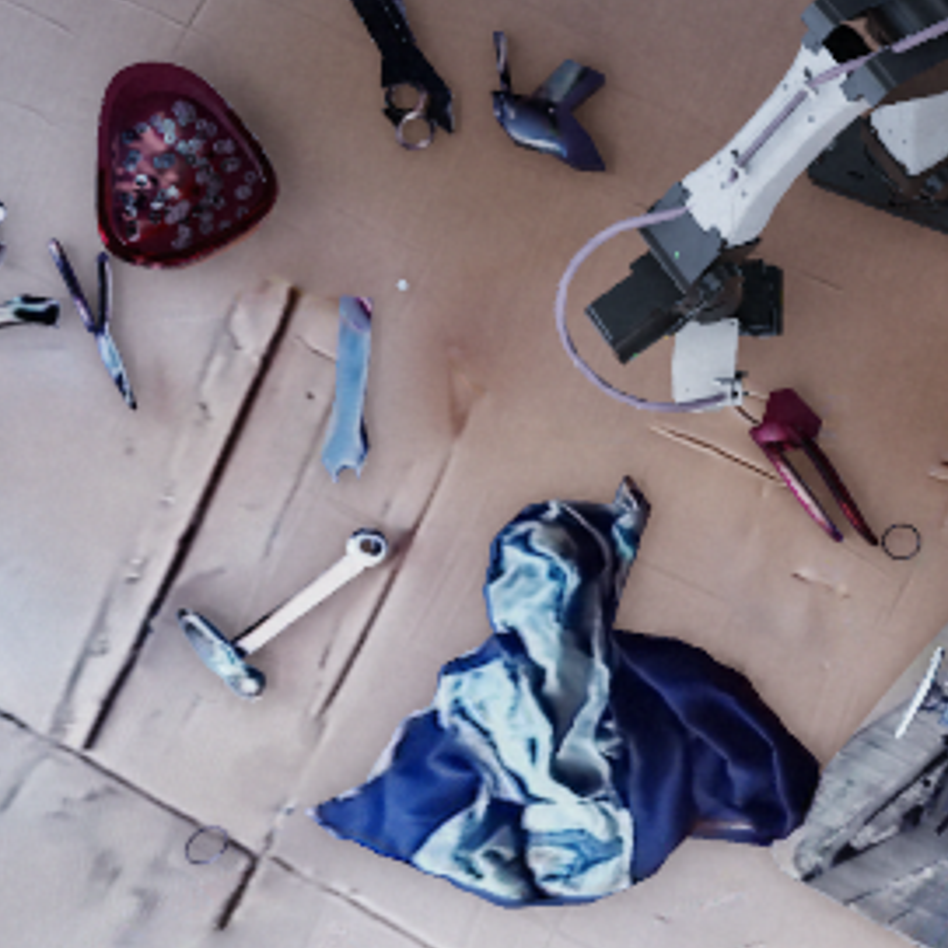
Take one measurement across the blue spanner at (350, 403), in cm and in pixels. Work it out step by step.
Physical span ≈ 16.0 cm
Opposite edges: (343, 468), (364, 297)
Span in pixels = √((364 − 343)² + (468 − 297)²) = 172 px
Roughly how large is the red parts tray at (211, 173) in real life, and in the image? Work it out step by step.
Physical span ≈ 19.0 cm
Opposite edges: (187, 70), (187, 268)
Span in pixels = 268 − 70 = 198 px
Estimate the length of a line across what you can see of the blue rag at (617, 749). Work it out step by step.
Physical span ≈ 29.3 cm
Opposite edges: (473, 650), (759, 846)
Span in pixels = √((759 − 473)² + (846 − 650)²) = 347 px
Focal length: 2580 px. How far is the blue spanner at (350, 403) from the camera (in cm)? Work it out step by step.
Distance from the camera = focal length × physical span / span in pixels = 2580 × 16.0 / 172 = 240.0 cm
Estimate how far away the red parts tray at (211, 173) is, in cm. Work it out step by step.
Distance from the camera = focal length × physical span / span in pixels = 2580 × 19.0 / 198 = 247.6 cm
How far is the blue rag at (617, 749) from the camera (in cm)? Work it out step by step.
Distance from the camera = focal length × physical span / span in pixels = 2580 × 29.3 / 347 = 217.9 cm
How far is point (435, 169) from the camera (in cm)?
237.4
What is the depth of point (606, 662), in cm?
220.9
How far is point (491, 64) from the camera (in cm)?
239.4
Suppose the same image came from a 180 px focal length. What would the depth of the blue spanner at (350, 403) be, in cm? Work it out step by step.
Distance from the camera = focal length × physical span / span in pixels = 180 × 16.0 / 172 = 16.7 cm
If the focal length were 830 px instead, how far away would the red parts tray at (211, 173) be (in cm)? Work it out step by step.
Distance from the camera = focal length × physical span / span in pixels = 830 × 19.0 / 198 = 79.6 cm
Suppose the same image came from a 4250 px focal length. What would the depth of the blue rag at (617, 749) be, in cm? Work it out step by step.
Distance from the camera = focal length × physical span / span in pixels = 4250 × 29.3 / 347 = 358.9 cm
